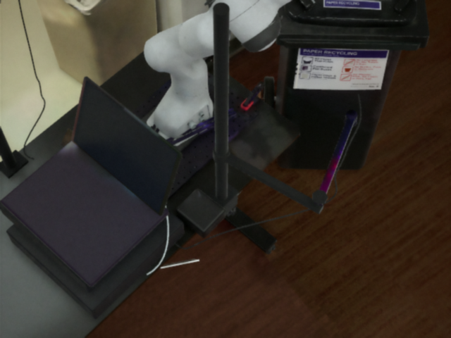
The width of the laptop located at (66, 197) is about 0.43 metres.
The camera sees the clamp located at (249, 98) at a depth of 2.57 metres.
The distance between the lens and the laptop located at (66, 197) is 2.25 metres.
